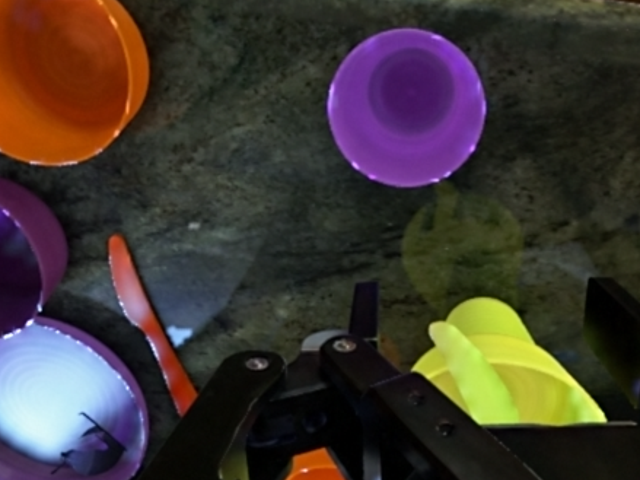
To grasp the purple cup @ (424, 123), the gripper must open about 7.8 centimetres.
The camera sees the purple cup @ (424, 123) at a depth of 33.9 centimetres.
